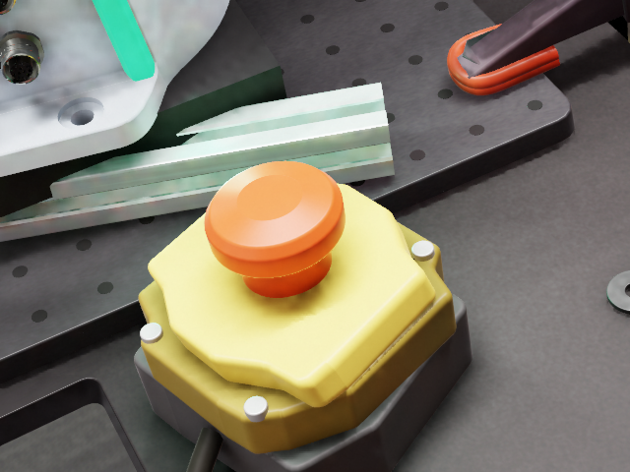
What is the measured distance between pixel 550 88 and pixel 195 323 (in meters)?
0.195

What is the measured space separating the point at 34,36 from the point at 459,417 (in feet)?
0.646

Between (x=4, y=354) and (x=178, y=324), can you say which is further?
(x=4, y=354)

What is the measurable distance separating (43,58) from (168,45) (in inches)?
1.85

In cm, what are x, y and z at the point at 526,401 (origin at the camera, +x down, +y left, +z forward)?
(5.4, -6.9, 47.8)

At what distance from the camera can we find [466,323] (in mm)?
476

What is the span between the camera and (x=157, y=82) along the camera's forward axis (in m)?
0.531

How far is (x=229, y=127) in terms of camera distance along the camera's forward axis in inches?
21.32

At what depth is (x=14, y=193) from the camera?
526 mm

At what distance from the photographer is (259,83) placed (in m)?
0.539

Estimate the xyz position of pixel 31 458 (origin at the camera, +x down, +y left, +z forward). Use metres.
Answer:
(0.240, 0.305, 1.568)

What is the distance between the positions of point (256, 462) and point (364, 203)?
3.52 inches

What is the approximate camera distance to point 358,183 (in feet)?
1.781

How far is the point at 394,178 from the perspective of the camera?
1.778 ft

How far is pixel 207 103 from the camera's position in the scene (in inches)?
21.07

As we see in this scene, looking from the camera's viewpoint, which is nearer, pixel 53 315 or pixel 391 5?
pixel 53 315

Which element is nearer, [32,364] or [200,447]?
[200,447]
